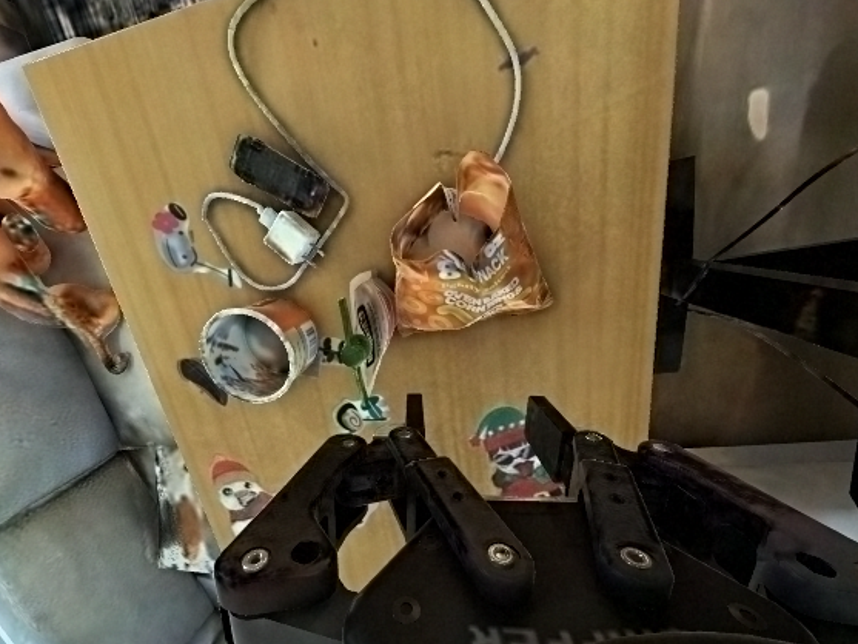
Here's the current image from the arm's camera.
does the gripper need to shift left to line up with the orange snack bag at column 489, row 247
Answer: No
Am I to the right of the small white charger plug at column 290, row 230, meaning I should slide left?
Answer: Yes
To center the surface at column 566, row 79 on the gripper's axis, what sideways and vertical motion is required (cm)?
Answer: Right 7.7 cm, up 18.6 cm
Is the gripper going to be short of the small white charger plug at column 290, row 230 even after moving 8.7 cm in the direction it points?
Answer: Yes
With depth held fixed, what translation aligns the gripper with the surface at column 627, row 307 (cm)?
Answer: Right 14.7 cm, up 3.0 cm
How far do you have to raise or lower the gripper, in its own frame, to point straight at the orange snack bag at column 489, row 247 (cm)?
Answer: Up 7.5 cm
